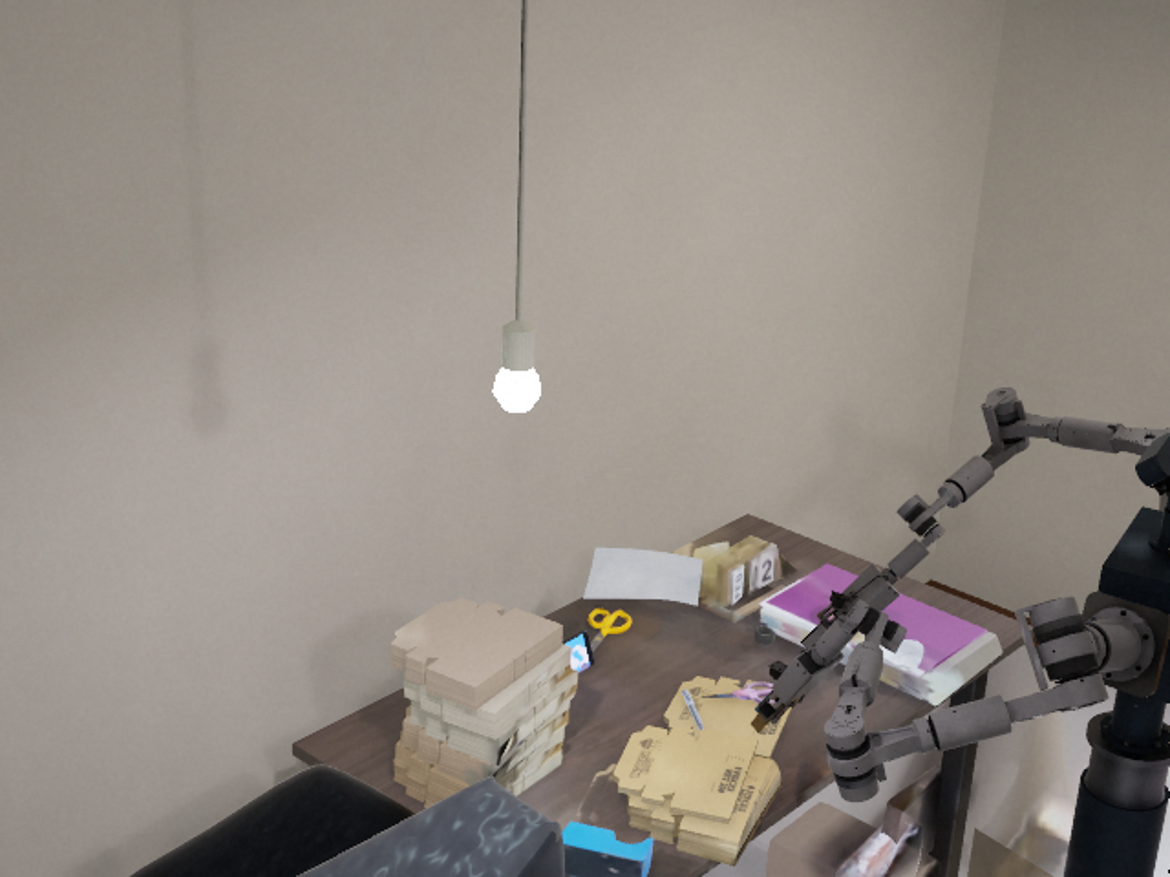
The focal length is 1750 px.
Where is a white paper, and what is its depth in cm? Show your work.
Pixel: (620, 576)
Opposite edges: (590, 572), (700, 579)
Size in the image = sqrt((700 - 590)**2 + (579 - 572)**2) = 110 px
Actual size ~ 24.3 cm
Depth = focal length * actual size / size in the image = 1750 * 24.3 / 110 = 386.6 cm
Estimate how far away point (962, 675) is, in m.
3.522
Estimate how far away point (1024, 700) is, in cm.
263.7
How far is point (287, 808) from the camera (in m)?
2.878
